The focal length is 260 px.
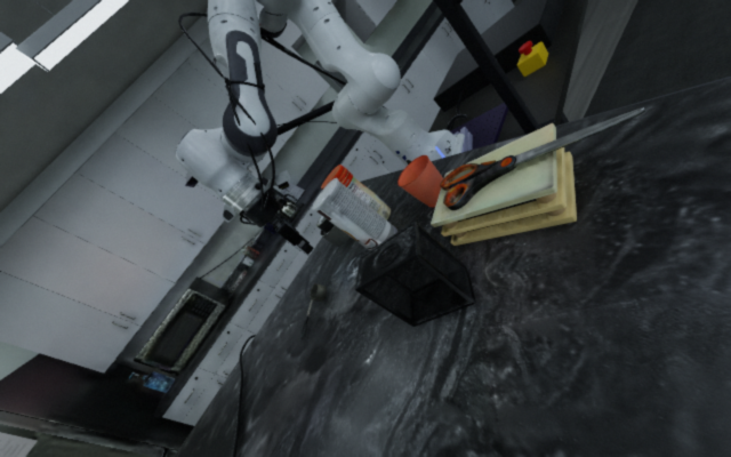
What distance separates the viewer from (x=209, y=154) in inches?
20.43

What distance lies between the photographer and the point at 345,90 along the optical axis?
28.03 inches

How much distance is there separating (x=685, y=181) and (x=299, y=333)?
2.207 feet

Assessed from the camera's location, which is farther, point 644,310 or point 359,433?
point 359,433

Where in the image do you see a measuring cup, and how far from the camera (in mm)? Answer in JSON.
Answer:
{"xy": [319, 295], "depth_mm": 618}

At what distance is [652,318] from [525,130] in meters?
0.62

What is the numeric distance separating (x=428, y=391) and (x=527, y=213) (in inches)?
9.16

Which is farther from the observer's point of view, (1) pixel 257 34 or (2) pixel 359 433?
(1) pixel 257 34

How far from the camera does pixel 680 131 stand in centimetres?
25.3

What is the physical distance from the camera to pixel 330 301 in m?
0.61

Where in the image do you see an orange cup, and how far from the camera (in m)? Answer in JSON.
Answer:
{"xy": [427, 181], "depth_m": 0.458}

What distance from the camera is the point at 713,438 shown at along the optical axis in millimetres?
147

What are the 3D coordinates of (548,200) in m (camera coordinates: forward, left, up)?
(0.276, -0.198, 0.030)

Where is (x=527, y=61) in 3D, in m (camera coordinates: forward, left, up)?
(0.857, -0.541, 0.560)

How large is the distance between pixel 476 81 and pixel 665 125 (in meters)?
1.00

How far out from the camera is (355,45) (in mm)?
662

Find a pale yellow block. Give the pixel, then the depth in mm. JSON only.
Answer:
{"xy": [529, 176], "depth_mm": 285}

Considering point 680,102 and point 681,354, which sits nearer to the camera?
point 681,354

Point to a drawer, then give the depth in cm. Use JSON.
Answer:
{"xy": [280, 262], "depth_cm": 227.8}

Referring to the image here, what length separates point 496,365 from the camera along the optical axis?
0.838 feet

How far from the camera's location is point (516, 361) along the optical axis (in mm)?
244
